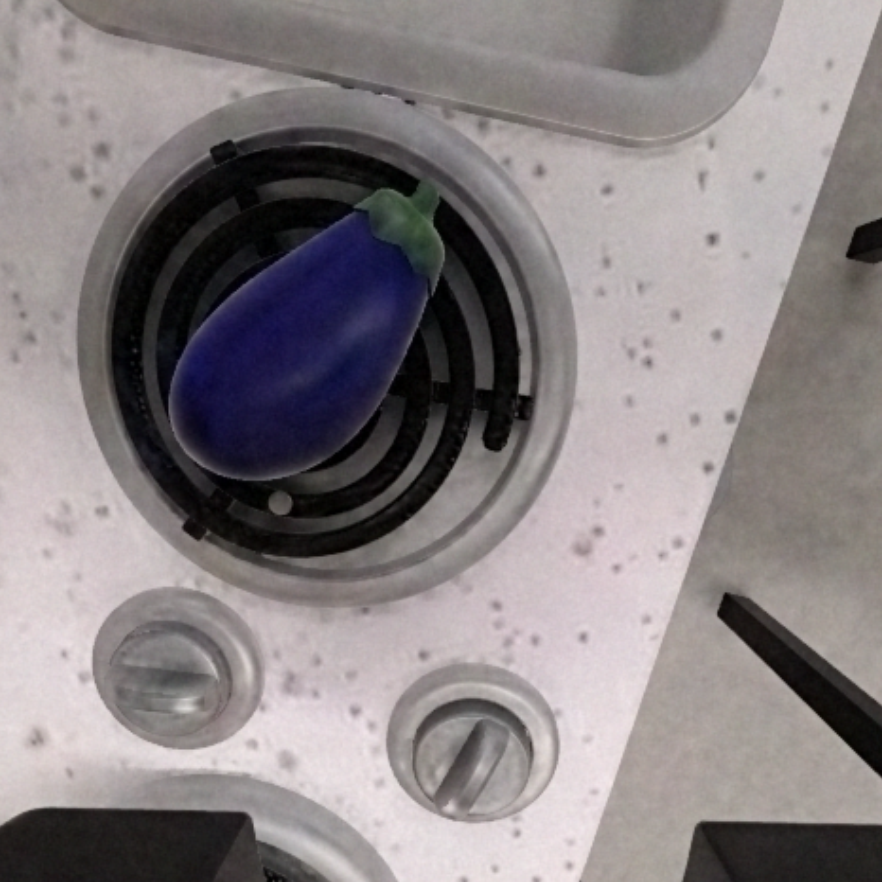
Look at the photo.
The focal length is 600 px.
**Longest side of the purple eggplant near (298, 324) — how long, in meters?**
0.068 m

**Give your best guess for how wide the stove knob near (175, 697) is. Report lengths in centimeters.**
3.5 cm

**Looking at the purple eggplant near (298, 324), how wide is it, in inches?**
1.3 in

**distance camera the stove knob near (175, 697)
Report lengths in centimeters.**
17.0 cm

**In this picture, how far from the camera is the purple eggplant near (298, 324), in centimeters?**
11.3 cm

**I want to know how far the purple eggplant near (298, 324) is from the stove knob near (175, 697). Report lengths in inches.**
4.5 in

